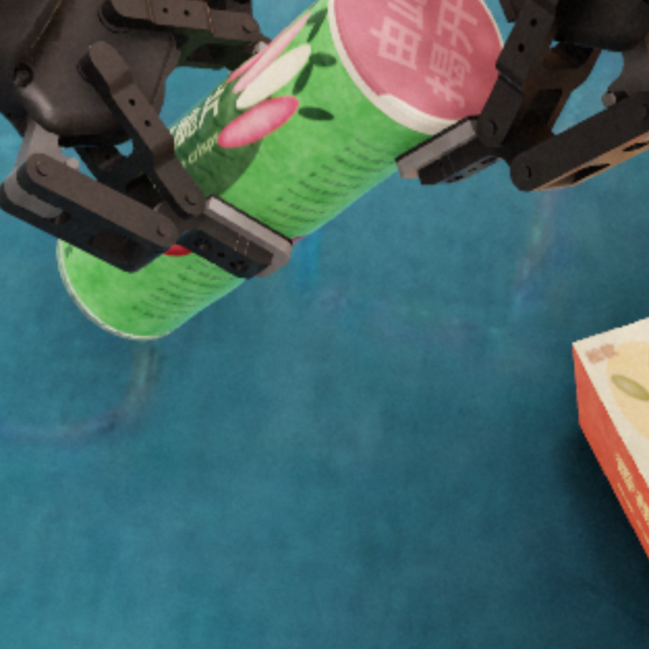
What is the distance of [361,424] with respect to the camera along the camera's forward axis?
0.797m

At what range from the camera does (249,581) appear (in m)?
0.761

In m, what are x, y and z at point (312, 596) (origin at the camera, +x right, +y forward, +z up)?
(-0.005, 0.758, -0.109)

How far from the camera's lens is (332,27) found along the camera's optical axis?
588mm

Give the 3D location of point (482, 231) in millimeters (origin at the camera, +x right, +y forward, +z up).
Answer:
(72, 847, 43)

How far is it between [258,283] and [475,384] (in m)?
0.109

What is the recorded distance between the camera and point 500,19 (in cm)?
91.1

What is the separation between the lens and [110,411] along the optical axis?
800 millimetres

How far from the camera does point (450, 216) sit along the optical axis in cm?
85.1

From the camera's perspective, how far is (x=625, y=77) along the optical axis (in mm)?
549

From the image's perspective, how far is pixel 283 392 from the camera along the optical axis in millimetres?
805

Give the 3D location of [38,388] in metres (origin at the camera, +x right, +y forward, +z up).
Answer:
(-0.125, 0.806, -0.028)

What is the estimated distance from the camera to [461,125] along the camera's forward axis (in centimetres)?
58.6
